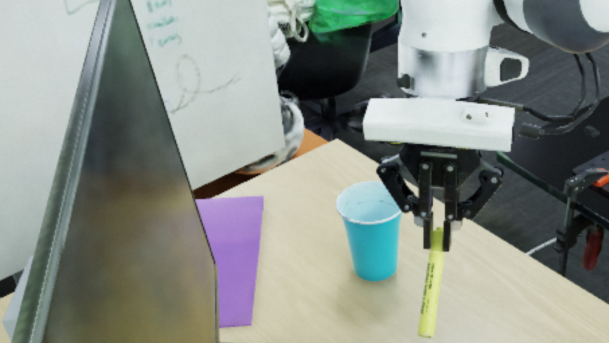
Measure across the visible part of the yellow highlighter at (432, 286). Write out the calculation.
Actual span ≈ 9.3 cm
Opposite edges: (425, 337), (437, 251)
Apparent span = √((437 − 425)² + (337 − 251)²) = 87 px
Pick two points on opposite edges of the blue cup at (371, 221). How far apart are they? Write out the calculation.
Actual span ≈ 13.9 cm
Opposite edges: (361, 183), (387, 278)
Apparent span = √((387 − 361)² + (278 − 183)²) = 98 px
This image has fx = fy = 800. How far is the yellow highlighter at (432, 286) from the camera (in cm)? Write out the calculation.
Depth = focal length × actual span ÷ apparent span = 800 × 9.3 ÷ 87 = 85.5 cm
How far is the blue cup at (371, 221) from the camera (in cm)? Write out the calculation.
Depth = focal length × actual span ÷ apparent span = 800 × 13.9 ÷ 98 = 113.5 cm
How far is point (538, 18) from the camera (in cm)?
69.7
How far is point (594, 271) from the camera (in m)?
2.259
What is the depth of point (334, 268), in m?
1.163
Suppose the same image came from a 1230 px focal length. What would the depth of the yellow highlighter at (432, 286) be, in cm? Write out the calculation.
Depth = focal length × actual span ÷ apparent span = 1230 × 9.3 ÷ 87 = 131.5 cm
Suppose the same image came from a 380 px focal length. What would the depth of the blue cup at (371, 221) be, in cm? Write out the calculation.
Depth = focal length × actual span ÷ apparent span = 380 × 13.9 ÷ 98 = 53.9 cm
